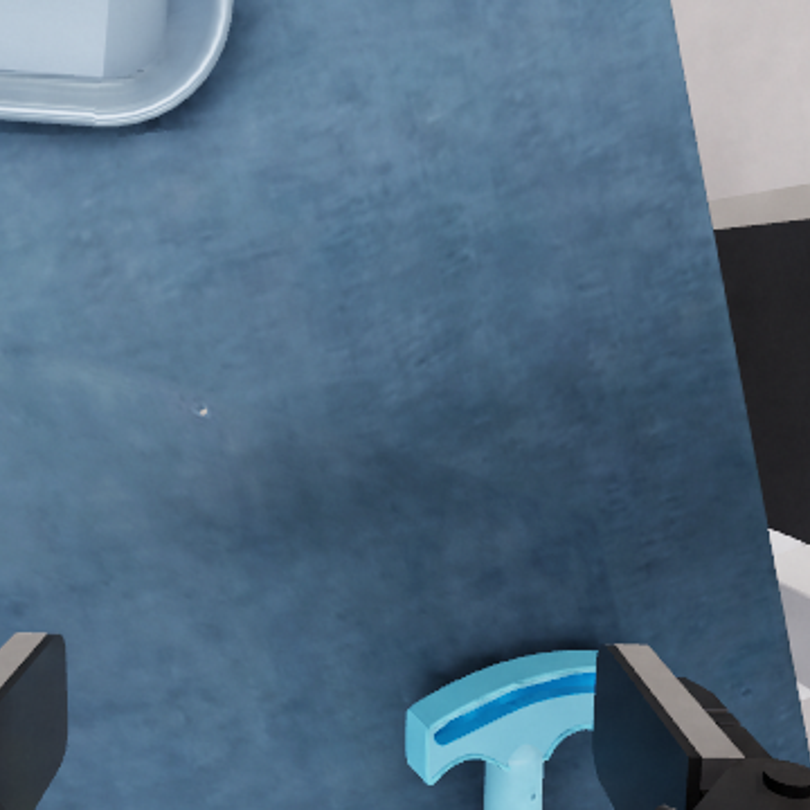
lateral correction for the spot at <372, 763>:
right
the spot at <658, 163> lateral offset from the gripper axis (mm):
right 88
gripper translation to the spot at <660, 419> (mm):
right 93; up 28; forward 111
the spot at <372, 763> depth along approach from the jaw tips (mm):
96
